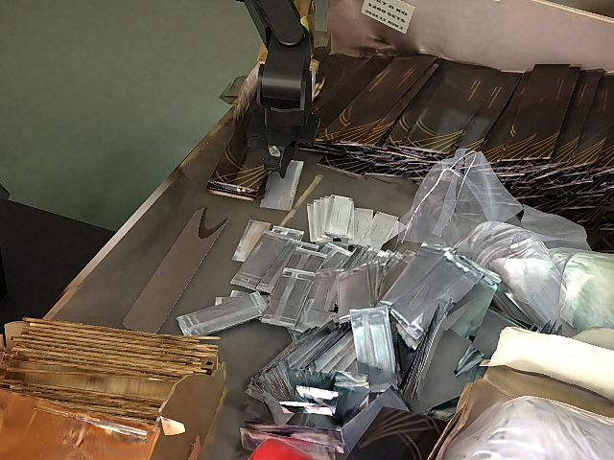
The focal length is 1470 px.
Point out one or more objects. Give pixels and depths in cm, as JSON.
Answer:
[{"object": "white sachet", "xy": [341, 216], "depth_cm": 220.7}, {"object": "clear grey packet", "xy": [284, 255], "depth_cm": 215.3}, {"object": "dark brown sleeve", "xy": [391, 78], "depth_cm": 243.4}]

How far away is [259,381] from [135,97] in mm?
1776

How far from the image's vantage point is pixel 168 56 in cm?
370.1

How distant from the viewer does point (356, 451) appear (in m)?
1.652

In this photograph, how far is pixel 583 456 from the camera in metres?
1.538

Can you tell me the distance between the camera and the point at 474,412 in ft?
5.451

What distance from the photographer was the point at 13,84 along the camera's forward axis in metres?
3.594

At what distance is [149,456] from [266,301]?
0.512m

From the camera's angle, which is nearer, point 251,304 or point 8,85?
point 251,304

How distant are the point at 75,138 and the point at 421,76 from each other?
124.2cm

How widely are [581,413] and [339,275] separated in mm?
575

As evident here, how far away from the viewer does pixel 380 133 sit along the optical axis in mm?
2292

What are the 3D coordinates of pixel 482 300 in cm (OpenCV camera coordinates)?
(23.1, 9.3, 194.3)

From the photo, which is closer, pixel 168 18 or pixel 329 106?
pixel 329 106

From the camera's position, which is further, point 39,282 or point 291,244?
point 39,282

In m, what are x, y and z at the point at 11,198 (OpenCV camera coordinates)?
(-0.653, -0.069, 3.261)

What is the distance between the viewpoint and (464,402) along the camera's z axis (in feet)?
5.507

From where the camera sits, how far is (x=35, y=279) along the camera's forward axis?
2.691 meters
